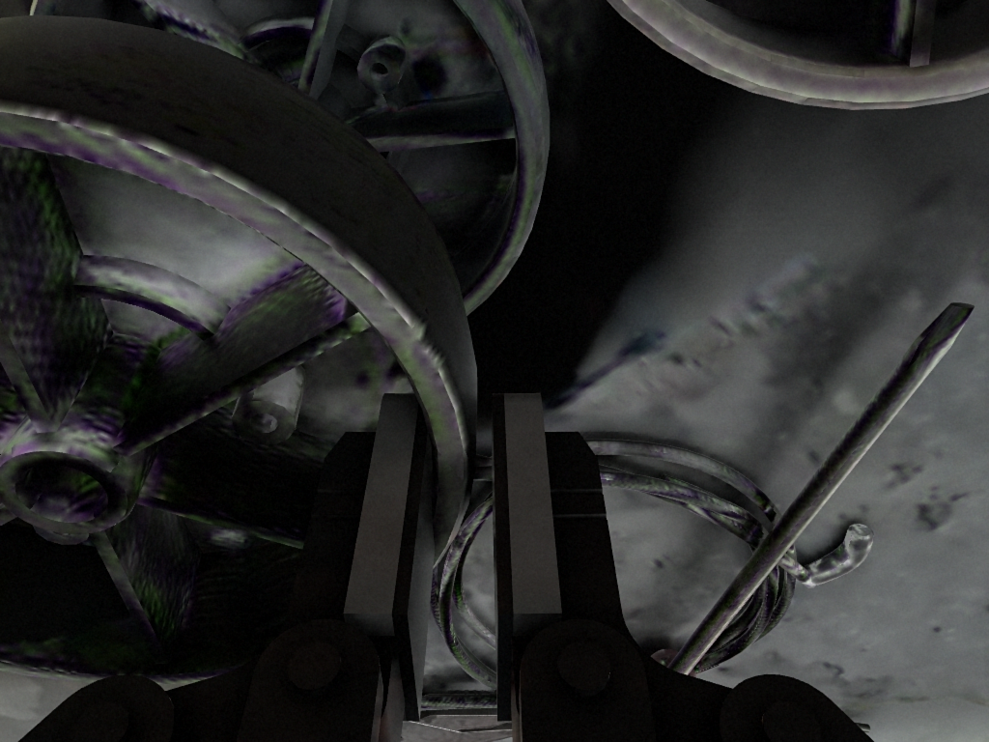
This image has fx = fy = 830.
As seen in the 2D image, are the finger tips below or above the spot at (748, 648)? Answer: above
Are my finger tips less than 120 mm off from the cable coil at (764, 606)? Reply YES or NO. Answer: NO
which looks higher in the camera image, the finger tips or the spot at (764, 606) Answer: the finger tips
